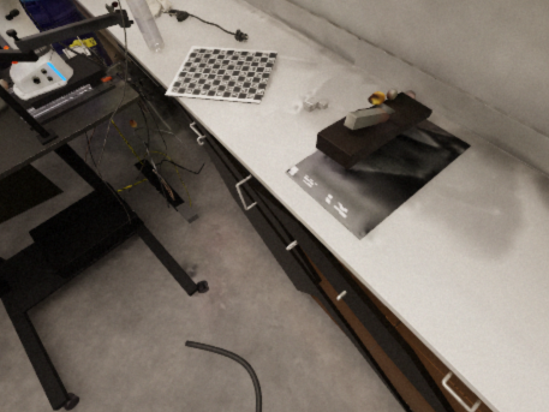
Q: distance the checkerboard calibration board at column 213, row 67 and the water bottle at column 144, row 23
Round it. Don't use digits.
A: thirty-three centimetres
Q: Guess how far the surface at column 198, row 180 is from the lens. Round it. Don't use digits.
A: two hundred ten centimetres
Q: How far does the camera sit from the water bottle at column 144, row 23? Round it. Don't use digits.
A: one hundred twenty-nine centimetres
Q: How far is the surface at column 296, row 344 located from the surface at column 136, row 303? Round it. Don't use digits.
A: ninety centimetres
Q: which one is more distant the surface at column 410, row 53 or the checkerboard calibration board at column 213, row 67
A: the checkerboard calibration board at column 213, row 67
